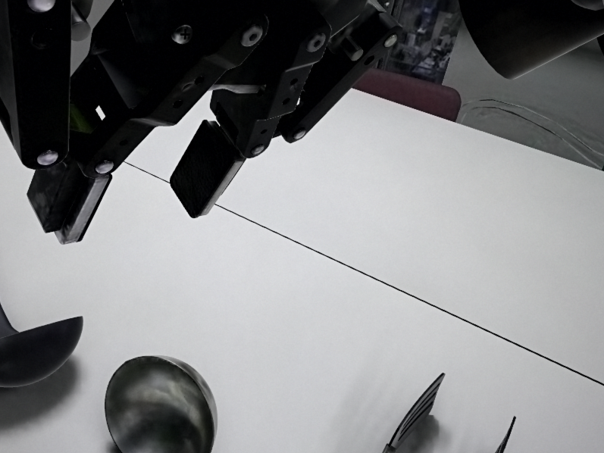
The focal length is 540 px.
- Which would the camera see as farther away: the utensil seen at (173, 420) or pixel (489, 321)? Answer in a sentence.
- Pixel (489, 321), it's more distant.
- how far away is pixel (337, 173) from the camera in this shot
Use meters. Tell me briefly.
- Roughly 0.910 metres.
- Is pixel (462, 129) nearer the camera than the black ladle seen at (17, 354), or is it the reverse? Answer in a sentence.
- The black ladle seen at (17, 354) is closest.
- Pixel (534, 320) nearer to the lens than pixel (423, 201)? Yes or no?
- Yes
